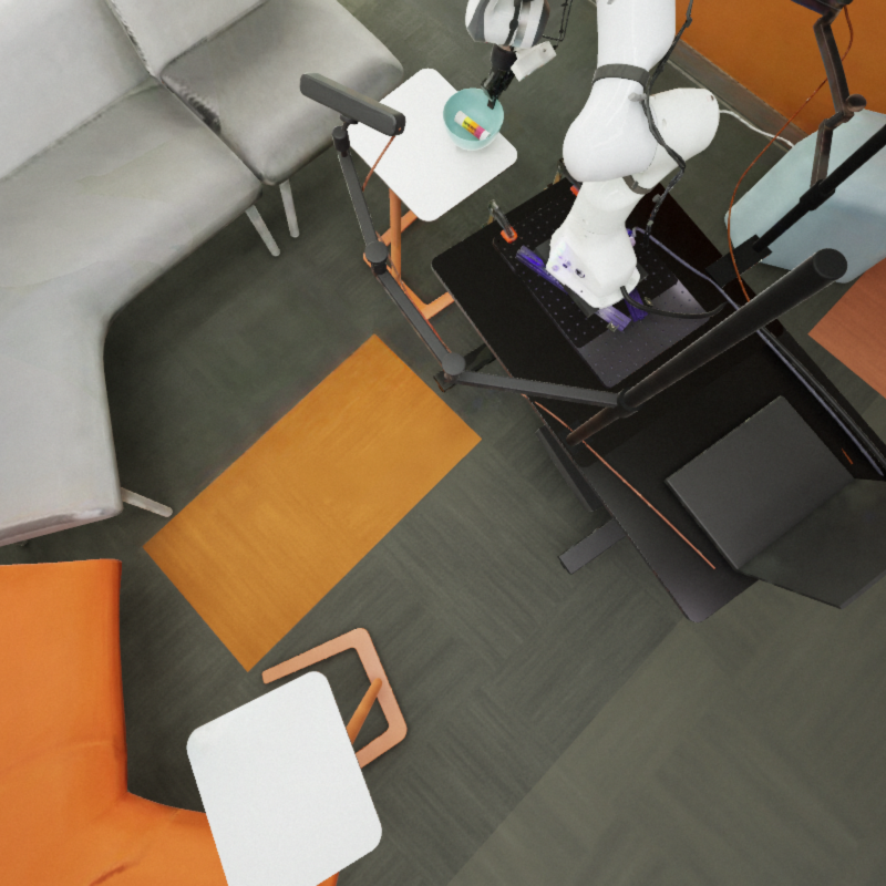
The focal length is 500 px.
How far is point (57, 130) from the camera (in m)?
1.71
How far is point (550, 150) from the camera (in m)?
2.17
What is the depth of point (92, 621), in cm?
138.6
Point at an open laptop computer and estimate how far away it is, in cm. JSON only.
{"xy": [803, 547], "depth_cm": 100.1}
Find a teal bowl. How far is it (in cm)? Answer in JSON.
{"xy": [477, 105], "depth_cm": 145.1}
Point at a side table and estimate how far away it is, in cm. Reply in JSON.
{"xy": [241, 761], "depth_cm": 116.0}
